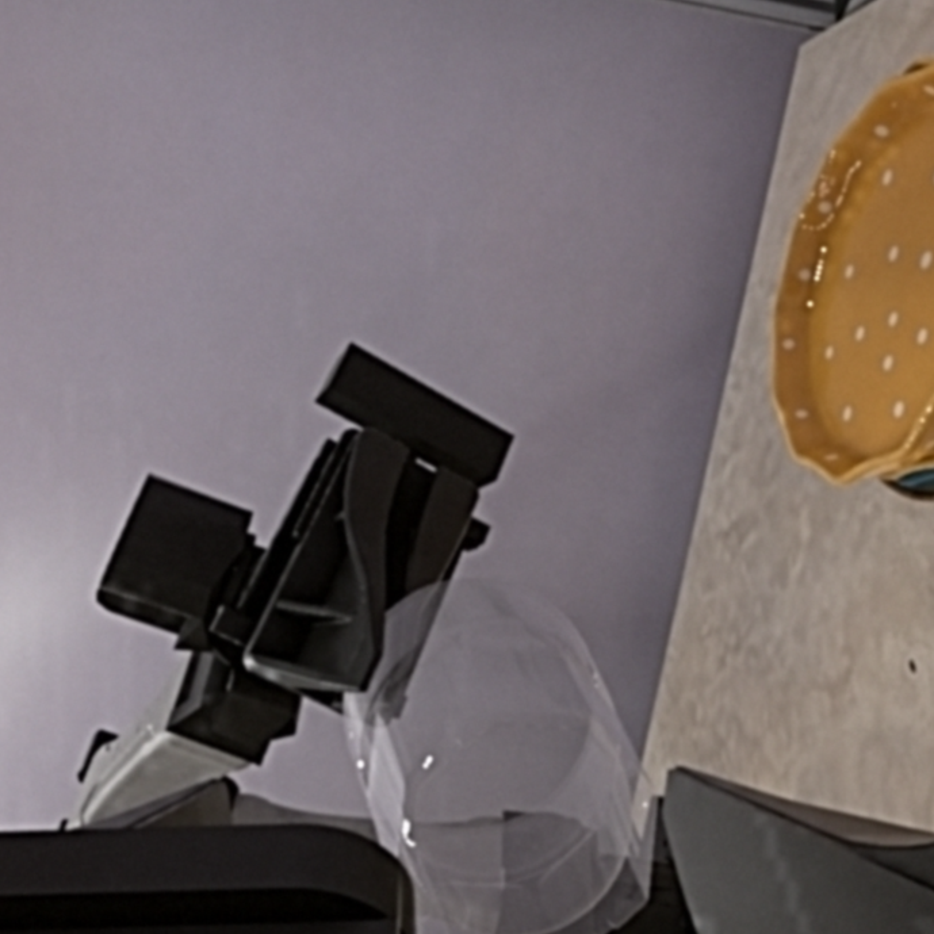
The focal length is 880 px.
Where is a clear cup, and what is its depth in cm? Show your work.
Pixel: (519, 697)
Edge pixels: (378, 836), (619, 721)
Apparent span = sqrt((619 - 378)^2 + (836 - 721)^2) = 267 px
Actual span ≈ 6.5 cm
Distance = focal length * actual span / apparent span = 880 * 6.5 / 267 = 21.4 cm
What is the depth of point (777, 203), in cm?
72.5
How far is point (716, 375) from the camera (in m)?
0.847
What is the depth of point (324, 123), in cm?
80.3
